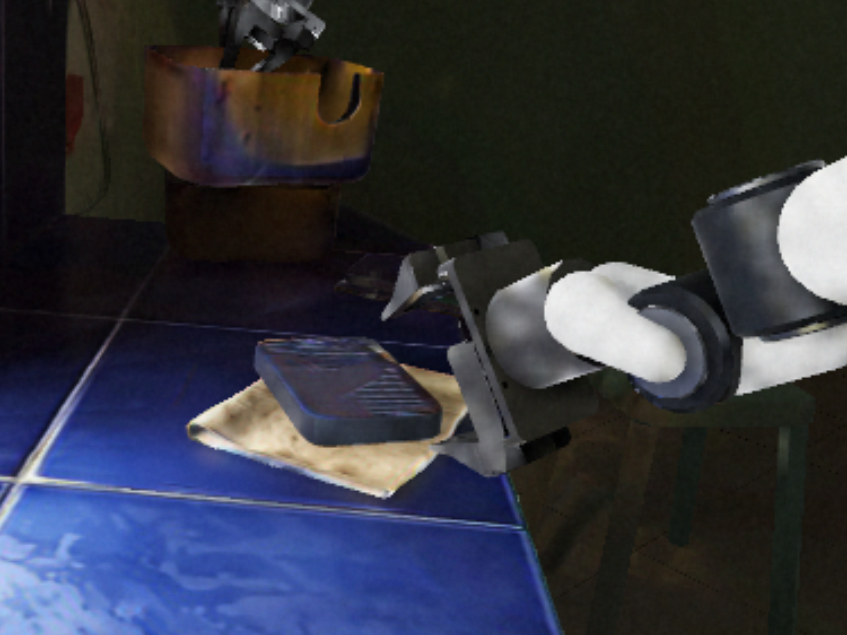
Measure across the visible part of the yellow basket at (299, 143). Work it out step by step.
Physical size ≈ 19.9 cm
Opposite edges: (142, 113), (377, 120)
Size in pixels = √((377 − 142)² + (120 − 113)²) = 235 px
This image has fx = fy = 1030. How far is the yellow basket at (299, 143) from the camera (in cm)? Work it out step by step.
Depth = focal length × physical size / size in pixels = 1030 × 19.9 / 235 = 87.2 cm
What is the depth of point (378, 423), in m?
0.660
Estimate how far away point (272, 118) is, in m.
0.815
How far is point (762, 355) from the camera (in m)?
0.425
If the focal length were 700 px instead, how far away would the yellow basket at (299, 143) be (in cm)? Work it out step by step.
Depth = focal length × physical size / size in pixels = 700 × 19.9 / 235 = 59.3 cm
